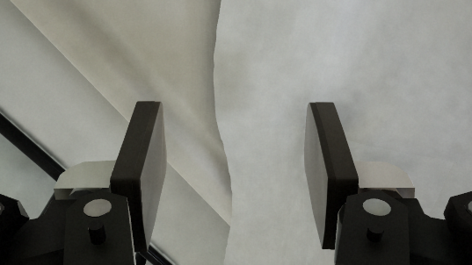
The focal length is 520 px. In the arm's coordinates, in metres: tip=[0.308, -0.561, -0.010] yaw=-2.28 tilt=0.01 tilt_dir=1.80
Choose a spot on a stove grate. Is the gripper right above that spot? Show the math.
Stove grate: pixel (4, 127)
Going straight down, the gripper lands at: (236, 92)
Error right in the image ≈ -0.104 m
Error up in the image ≈ -0.046 m
Image right, in the arm's axes = (cos(yaw), sin(yaw)) = (cos(-2.28), sin(-2.28)) = (-0.651, -0.759)
Image up, in the arm's axes = (-sin(yaw), cos(yaw)) = (0.759, -0.651)
Move = error right × image right + error up × image up = -0.104 × (-0.651, -0.759) + (-0.046) × (0.759, -0.651) = (0.033, 0.109) m
New position = tip + move = (0.308, -0.561) + (0.033, 0.109) = (0.341, -0.452) m
Distance to move = √(0.033² + 0.109²) = 0.114 m
Lined up (within 0.02 m)? 0.114 ≥ 0.02, so no
